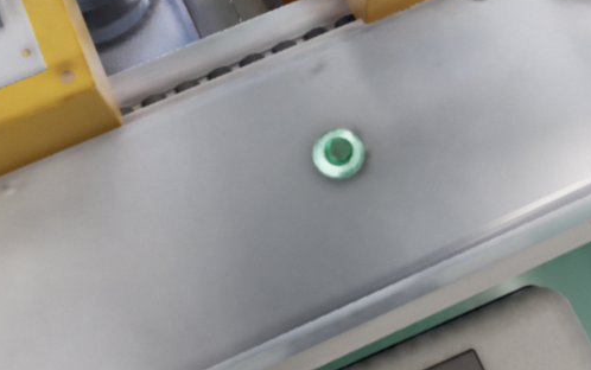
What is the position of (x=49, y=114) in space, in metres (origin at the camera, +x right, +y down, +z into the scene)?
(-0.092, -0.026, 0.276)

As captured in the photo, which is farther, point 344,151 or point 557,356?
point 557,356

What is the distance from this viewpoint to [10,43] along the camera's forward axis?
27.9 centimetres

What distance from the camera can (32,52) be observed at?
277 mm

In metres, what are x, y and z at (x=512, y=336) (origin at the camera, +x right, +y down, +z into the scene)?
(0.249, 0.174, 0.832)

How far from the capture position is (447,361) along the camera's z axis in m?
0.821

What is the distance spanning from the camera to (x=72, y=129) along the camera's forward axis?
0.963ft

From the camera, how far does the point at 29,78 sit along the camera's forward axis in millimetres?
275

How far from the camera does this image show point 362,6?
31.5 cm

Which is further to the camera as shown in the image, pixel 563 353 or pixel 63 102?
pixel 563 353

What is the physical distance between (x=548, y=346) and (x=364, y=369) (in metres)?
0.212

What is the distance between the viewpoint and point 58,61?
27.6 cm

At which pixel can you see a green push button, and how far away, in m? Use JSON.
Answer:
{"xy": [343, 152], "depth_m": 0.291}

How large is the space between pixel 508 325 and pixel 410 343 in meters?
0.115

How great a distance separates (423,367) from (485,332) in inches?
3.30

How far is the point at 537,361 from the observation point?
823mm

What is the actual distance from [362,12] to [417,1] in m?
0.026

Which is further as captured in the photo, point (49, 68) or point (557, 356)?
point (557, 356)
